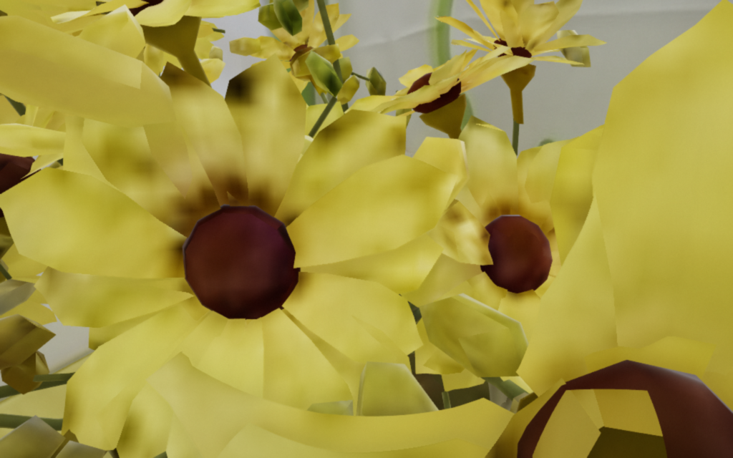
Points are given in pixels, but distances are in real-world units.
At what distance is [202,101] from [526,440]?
31 millimetres

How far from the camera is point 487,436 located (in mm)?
16

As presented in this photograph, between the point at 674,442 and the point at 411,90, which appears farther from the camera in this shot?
the point at 411,90

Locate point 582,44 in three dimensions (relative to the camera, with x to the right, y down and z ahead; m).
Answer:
(0.046, -0.039, 0.076)

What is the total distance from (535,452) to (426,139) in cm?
2.7

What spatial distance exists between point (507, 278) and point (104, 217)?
0.04 metres

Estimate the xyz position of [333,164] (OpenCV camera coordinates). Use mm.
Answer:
(-3, -6, 35)

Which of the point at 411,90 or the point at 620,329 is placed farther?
the point at 411,90

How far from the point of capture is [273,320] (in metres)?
0.03

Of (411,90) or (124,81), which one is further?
(411,90)

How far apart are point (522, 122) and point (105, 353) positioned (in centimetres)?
9.3

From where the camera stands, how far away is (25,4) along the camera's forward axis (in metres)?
0.06

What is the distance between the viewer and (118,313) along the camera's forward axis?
3.4 centimetres

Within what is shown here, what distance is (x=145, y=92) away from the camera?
0.03 m

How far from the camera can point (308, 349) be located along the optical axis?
34 mm

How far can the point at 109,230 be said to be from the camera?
0.03 metres

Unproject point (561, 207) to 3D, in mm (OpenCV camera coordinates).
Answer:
(10, -1, 18)

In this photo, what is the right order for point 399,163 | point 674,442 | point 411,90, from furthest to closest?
point 411,90, point 399,163, point 674,442

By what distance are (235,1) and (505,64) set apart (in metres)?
0.05

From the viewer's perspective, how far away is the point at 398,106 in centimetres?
7.2

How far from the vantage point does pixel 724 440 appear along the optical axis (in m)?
0.01

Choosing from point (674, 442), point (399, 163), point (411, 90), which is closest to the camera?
point (674, 442)
